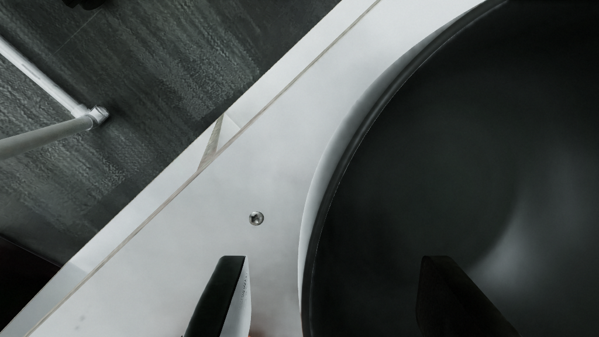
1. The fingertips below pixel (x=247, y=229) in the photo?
Yes.
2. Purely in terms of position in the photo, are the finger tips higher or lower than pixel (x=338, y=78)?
In the photo, the finger tips appear lower than pixel (x=338, y=78).
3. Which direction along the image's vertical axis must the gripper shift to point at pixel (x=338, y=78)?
In the gripper's camera frame, the direction toward pixel (x=338, y=78) is up.
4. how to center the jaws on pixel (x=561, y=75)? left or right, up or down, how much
The end effector points straight at pixel (x=561, y=75) after shifting 10.2 centimetres right and 5.6 centimetres up.
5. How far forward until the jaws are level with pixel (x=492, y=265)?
The fingertips would come level with pixel (x=492, y=265) after a forward move of 7.5 centimetres.
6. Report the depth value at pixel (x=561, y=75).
The estimated depth of pixel (x=561, y=75) from the camera is 12.8 centimetres.
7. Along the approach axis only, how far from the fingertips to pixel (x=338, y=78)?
The gripper's remaining advance to be level with pixel (x=338, y=78) is 6.6 centimetres.
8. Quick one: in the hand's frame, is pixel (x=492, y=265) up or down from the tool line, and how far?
For the arm to point straight at pixel (x=492, y=265), its up/down shift in gripper coordinates is 4.6 centimetres down.
